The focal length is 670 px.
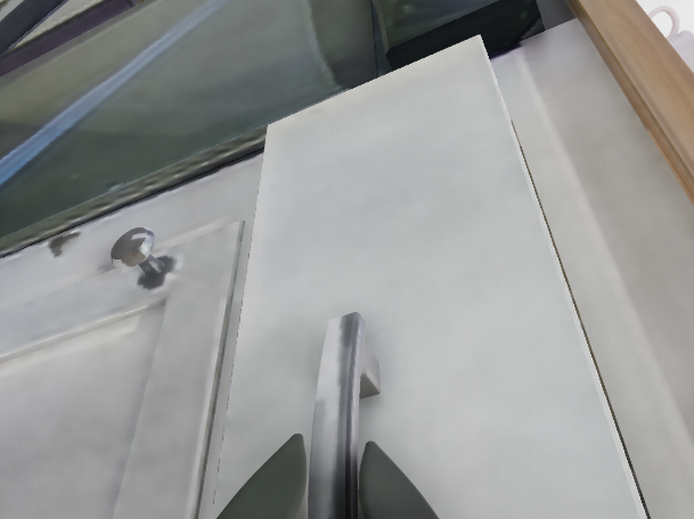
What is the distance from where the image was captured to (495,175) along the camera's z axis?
250mm

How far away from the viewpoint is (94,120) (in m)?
0.610

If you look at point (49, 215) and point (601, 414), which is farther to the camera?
point (49, 215)

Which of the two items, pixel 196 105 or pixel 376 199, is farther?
pixel 196 105

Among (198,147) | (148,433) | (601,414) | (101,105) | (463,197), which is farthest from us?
(101,105)

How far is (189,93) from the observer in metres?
0.549

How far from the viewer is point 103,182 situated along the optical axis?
507 mm

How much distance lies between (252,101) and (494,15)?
18.3 centimetres

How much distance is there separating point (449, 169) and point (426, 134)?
1.16 inches

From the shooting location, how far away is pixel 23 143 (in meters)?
0.655

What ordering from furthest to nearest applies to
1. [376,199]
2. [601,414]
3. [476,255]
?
1. [376,199]
2. [476,255]
3. [601,414]

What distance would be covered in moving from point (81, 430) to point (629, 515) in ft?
0.928

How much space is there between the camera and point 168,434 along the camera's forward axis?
0.312 m

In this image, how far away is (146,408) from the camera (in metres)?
0.330

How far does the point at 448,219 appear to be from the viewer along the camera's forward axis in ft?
0.806

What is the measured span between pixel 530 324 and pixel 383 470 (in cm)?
7.1

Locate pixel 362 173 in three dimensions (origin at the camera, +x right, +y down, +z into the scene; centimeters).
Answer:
(0.7, -3.7, 28.9)

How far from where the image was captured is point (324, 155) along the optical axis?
0.313 meters

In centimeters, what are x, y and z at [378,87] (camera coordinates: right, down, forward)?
(1.6, -8.7, 33.3)

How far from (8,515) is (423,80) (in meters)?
0.294

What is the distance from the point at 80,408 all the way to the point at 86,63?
0.515 meters

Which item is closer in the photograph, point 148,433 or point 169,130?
point 148,433

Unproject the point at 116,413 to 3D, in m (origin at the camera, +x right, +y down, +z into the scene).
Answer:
(-0.119, 0.080, 0.345)
